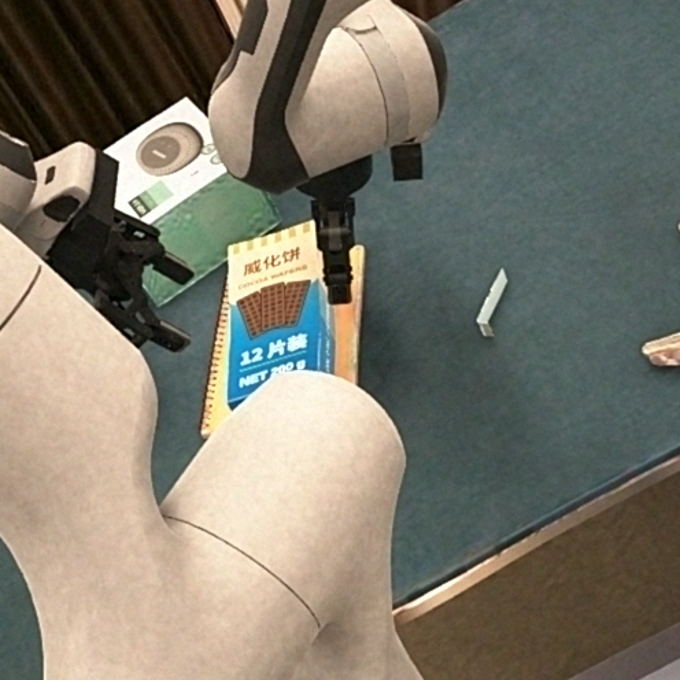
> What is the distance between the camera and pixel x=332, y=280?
I'd estimate 114 cm.
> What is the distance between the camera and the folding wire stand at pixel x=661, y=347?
I'd estimate 110 cm.
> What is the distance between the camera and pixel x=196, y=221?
I'd estimate 137 cm.
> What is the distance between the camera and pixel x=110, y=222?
I'd estimate 112 cm.
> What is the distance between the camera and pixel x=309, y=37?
I'd estimate 83 cm.
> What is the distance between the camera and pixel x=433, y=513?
I'd estimate 110 cm.
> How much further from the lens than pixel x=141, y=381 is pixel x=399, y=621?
About 43 cm further away.
